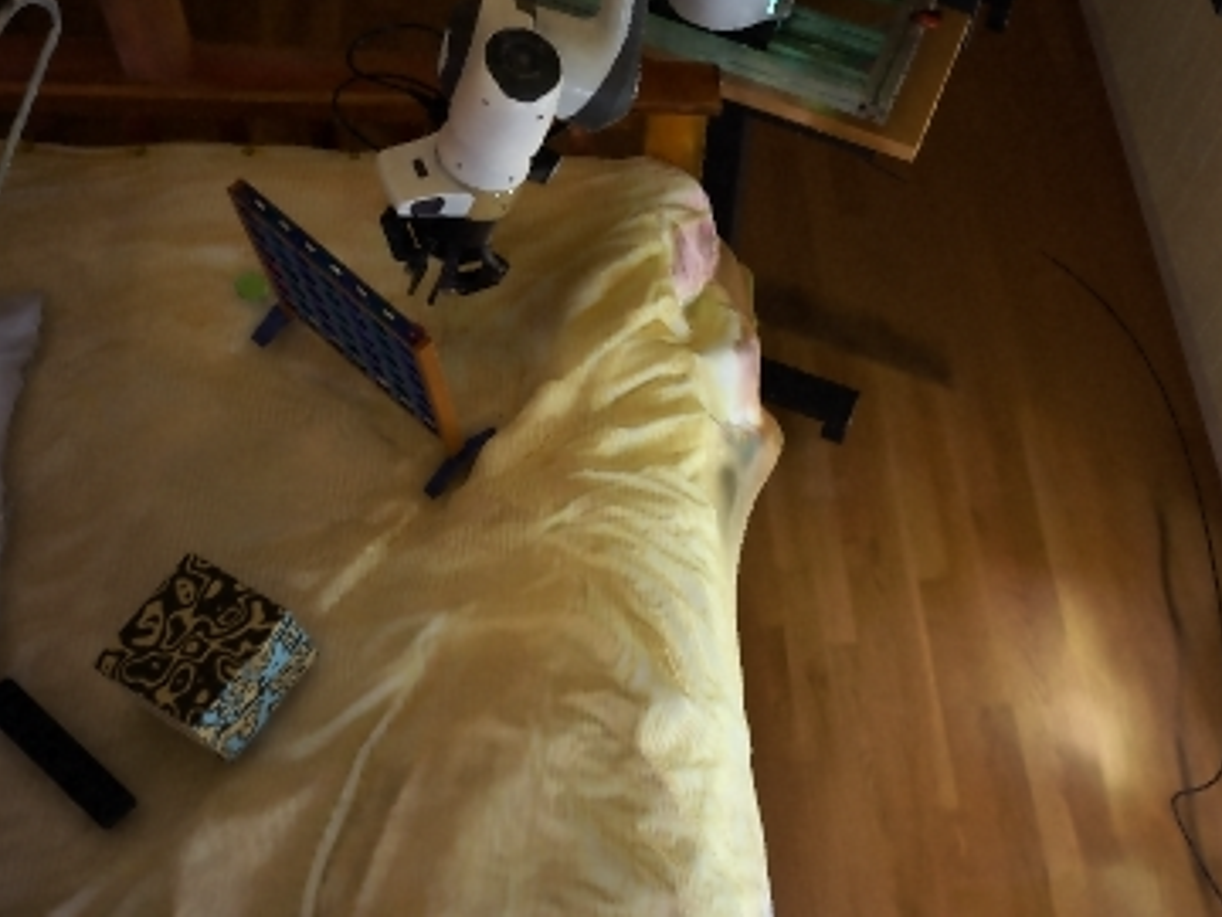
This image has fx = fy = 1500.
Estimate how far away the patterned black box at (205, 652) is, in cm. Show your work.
Real size ≈ 14.8 cm
Edge pixels: (145, 605), (274, 706)
Size in pixels = √((274 − 145)² + (706 − 605)²) = 164 px
Distance = focal length × real size / size in pixels = 1500 × 14.8 / 164 = 135.4 cm
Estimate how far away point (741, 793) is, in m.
1.575
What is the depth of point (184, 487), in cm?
150.6
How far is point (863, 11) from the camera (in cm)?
197.5
